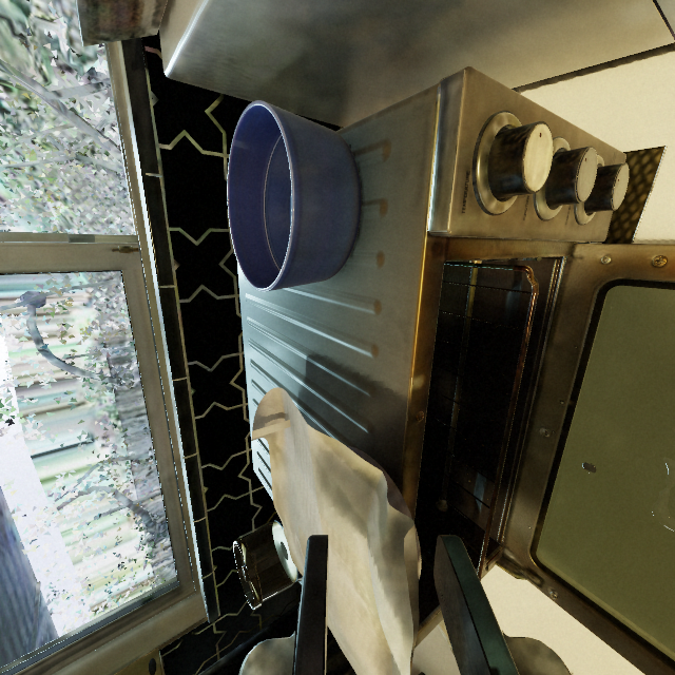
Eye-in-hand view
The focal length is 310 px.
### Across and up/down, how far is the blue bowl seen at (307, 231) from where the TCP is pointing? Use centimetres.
3.2 cm to the left, then 10.8 cm up

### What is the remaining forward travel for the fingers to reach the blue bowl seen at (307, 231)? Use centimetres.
9.4 cm

